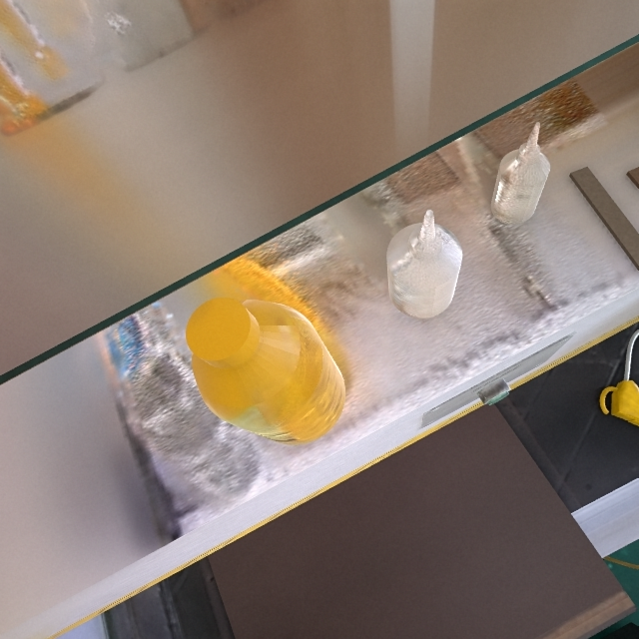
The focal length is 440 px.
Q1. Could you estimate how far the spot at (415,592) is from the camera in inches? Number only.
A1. 26.7

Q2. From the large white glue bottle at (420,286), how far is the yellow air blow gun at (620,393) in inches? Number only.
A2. 23.6

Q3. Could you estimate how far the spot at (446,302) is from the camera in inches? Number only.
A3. 13.5

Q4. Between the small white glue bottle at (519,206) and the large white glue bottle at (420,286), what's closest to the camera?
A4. large white glue bottle

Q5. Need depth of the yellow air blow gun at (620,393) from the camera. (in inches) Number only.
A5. 28.1

